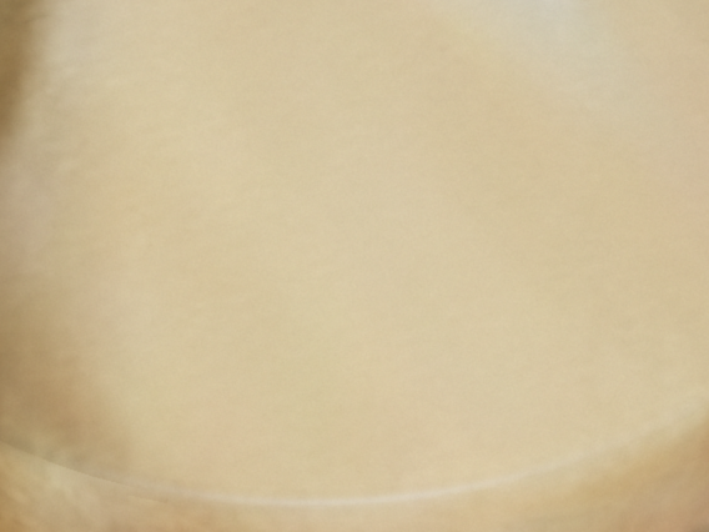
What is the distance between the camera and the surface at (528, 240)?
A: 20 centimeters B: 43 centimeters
B

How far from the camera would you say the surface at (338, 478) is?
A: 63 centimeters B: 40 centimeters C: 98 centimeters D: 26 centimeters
B

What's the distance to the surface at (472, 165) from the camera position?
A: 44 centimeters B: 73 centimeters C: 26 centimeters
A

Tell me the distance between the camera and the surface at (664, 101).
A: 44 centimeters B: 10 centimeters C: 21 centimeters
A

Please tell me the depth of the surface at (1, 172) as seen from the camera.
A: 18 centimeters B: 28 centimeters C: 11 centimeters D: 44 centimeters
D

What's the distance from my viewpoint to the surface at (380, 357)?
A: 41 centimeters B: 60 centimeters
A

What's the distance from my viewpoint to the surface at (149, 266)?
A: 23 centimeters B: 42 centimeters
B

